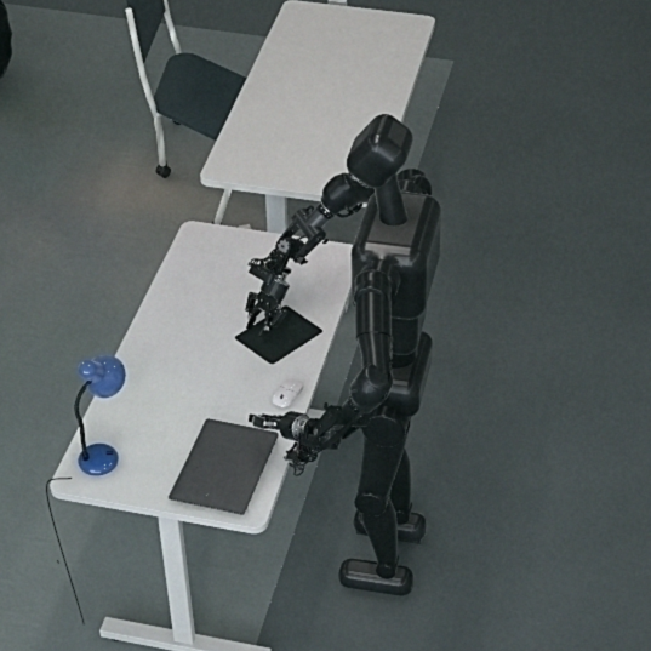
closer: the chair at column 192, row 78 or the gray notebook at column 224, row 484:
the gray notebook
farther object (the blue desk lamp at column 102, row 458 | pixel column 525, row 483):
pixel column 525, row 483
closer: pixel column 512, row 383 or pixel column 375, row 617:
pixel column 375, row 617
